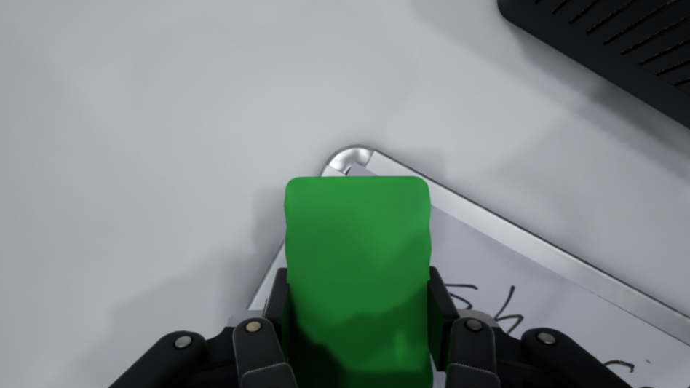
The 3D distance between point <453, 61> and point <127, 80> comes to 19.0 centimetres.
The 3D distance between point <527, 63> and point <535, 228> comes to 9.4 centimetres.
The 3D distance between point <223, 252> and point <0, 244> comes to 13.1 centimetres.
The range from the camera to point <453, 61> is 20.8 centimetres.
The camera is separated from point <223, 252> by 20.4 centimetres.
